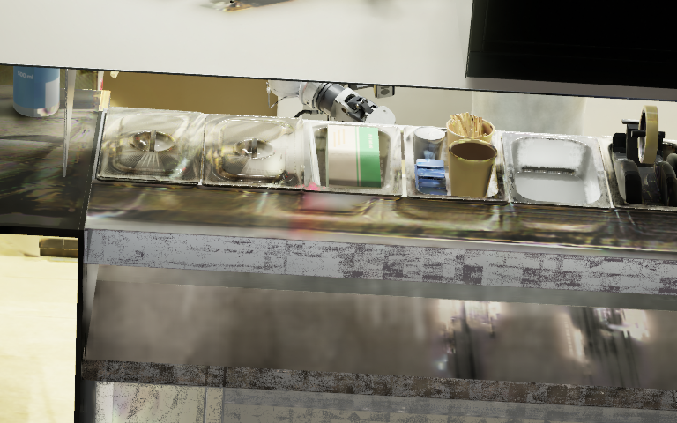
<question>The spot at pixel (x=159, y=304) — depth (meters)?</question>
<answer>4.39</answer>
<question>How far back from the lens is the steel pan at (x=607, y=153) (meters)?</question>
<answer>4.45</answer>
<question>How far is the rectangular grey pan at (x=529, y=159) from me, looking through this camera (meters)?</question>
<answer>4.52</answer>
